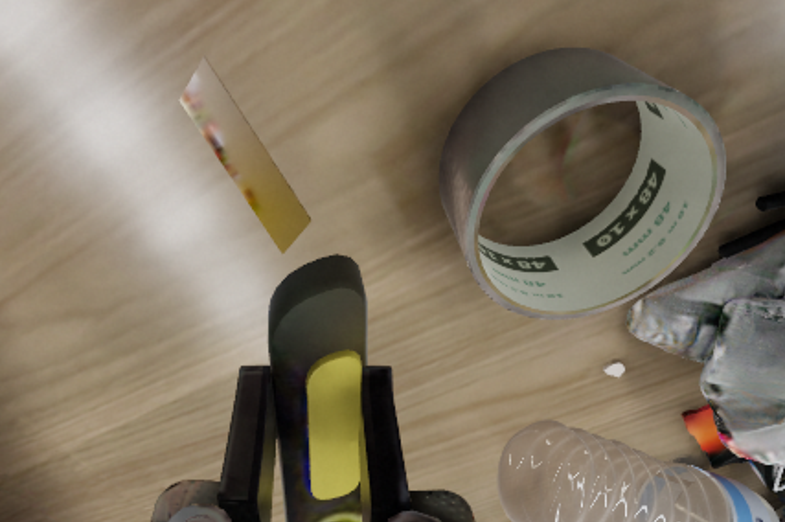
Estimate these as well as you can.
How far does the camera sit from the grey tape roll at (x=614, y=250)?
about 21.4 centimetres
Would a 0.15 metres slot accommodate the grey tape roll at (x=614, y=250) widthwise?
yes
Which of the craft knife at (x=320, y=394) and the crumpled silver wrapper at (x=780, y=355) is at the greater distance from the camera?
the crumpled silver wrapper
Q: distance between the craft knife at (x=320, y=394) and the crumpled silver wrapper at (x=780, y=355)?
about 22.0 centimetres
